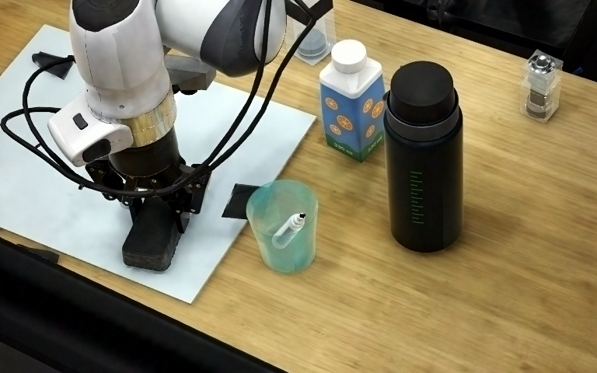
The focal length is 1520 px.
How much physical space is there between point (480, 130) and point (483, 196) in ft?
0.33

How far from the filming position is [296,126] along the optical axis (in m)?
1.80

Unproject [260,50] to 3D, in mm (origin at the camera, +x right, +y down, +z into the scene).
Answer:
(-37, -134, 1486)

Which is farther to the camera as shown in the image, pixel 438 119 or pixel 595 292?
pixel 595 292

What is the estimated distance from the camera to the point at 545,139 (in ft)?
5.78

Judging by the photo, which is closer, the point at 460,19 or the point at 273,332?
the point at 273,332

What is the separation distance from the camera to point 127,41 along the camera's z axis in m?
1.45

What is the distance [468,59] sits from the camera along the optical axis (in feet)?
6.08

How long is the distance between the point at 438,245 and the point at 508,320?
0.12 m

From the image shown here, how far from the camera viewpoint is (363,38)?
189.2cm

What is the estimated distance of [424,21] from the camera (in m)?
2.25

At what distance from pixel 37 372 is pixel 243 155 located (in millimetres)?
603

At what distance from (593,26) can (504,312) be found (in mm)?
1414

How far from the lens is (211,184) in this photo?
1757mm

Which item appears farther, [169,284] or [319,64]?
[319,64]

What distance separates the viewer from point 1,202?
5.798 feet

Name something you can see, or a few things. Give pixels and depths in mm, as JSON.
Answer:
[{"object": "black block", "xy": [141, 240], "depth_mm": 1678}, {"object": "small silver lid", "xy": [538, 64], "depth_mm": 1730}, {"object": "black bottle", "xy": [417, 169], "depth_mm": 1562}, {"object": "blue carton", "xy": [356, 131], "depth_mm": 1719}, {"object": "teal cup", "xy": [273, 213], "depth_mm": 1680}, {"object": "small clear container", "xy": [532, 106], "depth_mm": 1767}]

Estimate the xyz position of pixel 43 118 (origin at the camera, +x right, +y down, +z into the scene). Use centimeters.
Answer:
(-31.0, -8.3, 184.6)
